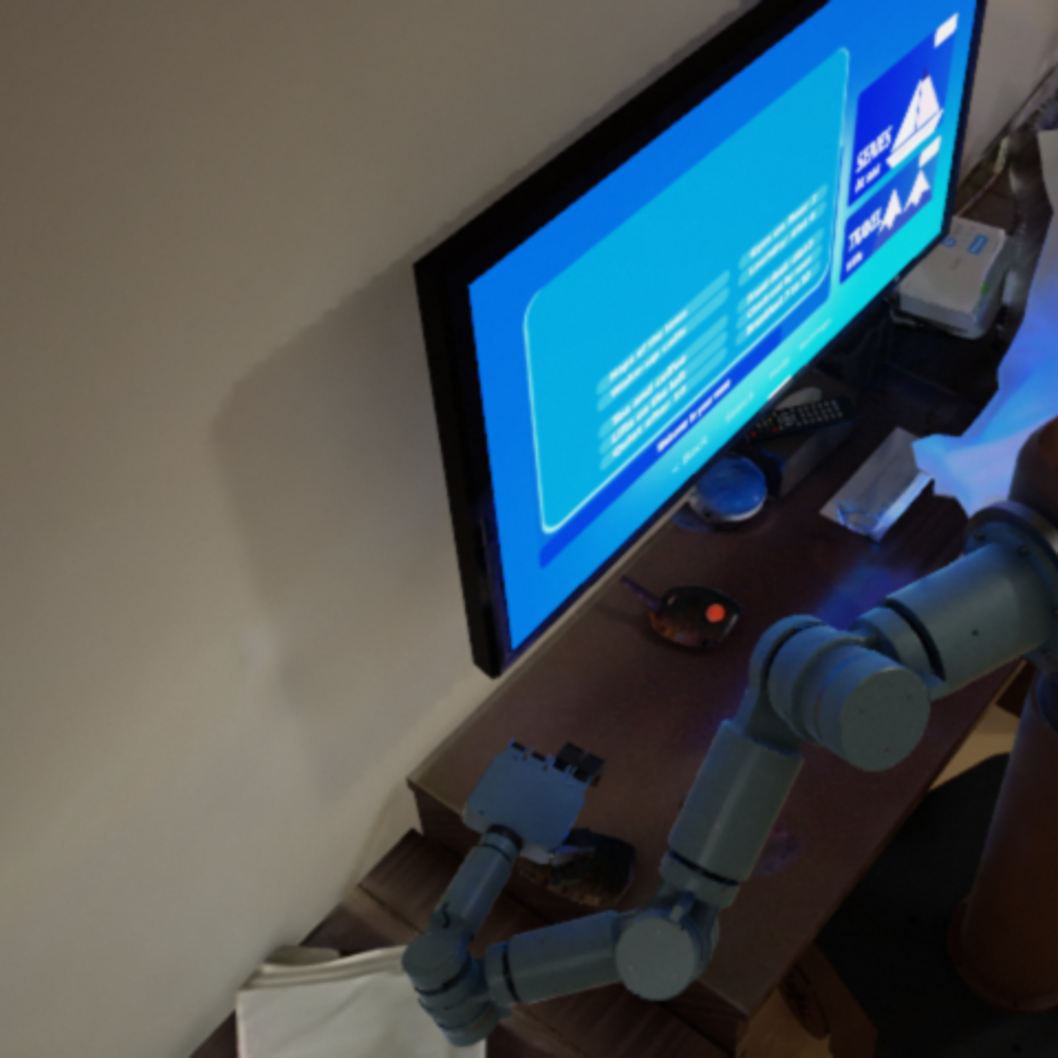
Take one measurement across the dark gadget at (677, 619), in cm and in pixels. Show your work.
Actual size ≈ 7.4 cm
Edges: (675, 641), (682, 586)
Size in the image = √((682 - 675)² + (641 - 586)²) = 55 px
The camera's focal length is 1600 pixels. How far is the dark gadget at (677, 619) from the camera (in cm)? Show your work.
Distance = focal length · actual size / size in the image = 1600 · 7.4 / 55 = 215.3 cm
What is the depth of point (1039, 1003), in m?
2.12
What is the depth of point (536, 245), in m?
1.42
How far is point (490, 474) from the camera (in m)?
1.54
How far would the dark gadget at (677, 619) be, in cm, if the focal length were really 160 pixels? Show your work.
Distance = focal length · actual size / size in the image = 160 · 7.4 / 55 = 21.5 cm
